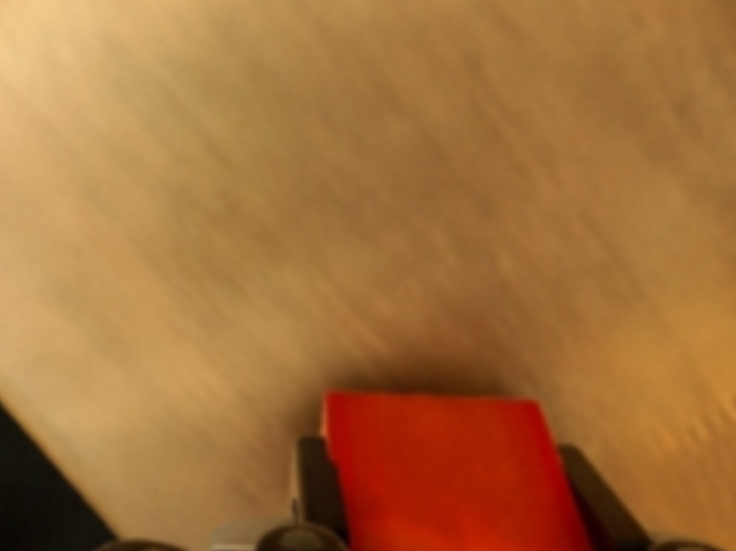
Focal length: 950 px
How far from the spot at pixel (109, 275) is the spot at pixel (146, 118) in m? Return JSON.
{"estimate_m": 0.028}
How far from the spot at pixel (380, 146) is the spot at pixel (611, 257) in m? Return JSON.
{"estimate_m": 0.047}
How far from the spot at pixel (691, 183) is the spot at pixel (408, 530) in m? Return JSON.
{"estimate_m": 0.082}
